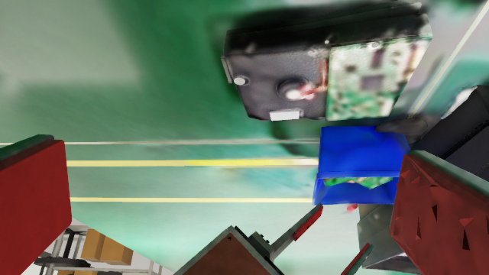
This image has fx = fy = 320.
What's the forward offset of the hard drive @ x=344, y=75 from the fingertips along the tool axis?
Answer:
18.1 cm
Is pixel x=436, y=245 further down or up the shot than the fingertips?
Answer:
down
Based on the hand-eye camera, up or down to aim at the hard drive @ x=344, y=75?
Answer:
up
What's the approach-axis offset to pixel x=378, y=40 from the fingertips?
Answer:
16.2 cm
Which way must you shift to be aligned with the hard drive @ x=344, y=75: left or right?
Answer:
right
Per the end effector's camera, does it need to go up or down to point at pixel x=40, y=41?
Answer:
up
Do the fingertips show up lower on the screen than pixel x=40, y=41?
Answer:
yes
